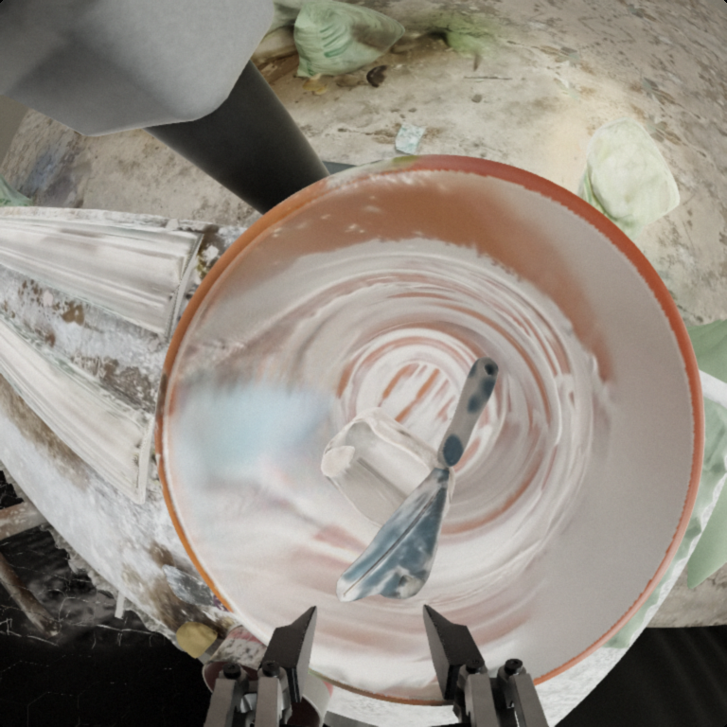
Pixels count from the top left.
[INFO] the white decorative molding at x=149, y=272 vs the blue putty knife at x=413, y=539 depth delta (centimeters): 13.5
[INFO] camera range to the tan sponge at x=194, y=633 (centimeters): 36.4
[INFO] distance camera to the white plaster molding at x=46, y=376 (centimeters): 41.7
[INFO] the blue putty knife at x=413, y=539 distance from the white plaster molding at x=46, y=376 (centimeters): 60.0
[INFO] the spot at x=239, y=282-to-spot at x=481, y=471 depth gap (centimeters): 13.3
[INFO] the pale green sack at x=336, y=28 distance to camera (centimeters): 93.0
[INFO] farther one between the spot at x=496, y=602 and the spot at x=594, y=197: spot at x=594, y=197
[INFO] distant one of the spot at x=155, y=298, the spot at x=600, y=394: spot at x=155, y=298
